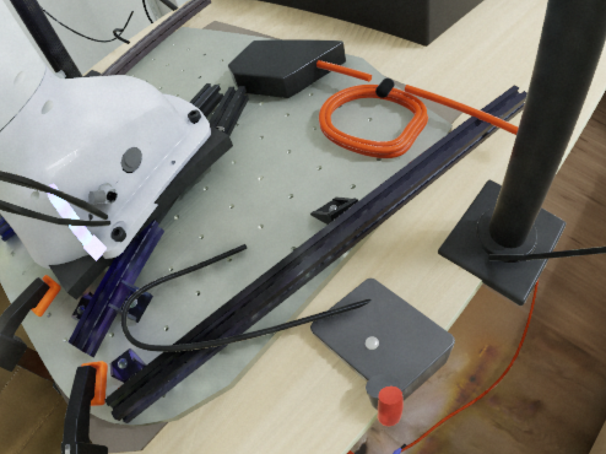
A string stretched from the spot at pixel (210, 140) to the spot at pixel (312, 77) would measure 6 in.
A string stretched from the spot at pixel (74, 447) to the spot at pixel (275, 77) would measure 16 in.
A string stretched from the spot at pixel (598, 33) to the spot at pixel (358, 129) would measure 11 in.
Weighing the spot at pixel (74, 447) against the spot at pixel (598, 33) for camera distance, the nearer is the spot at pixel (598, 33).
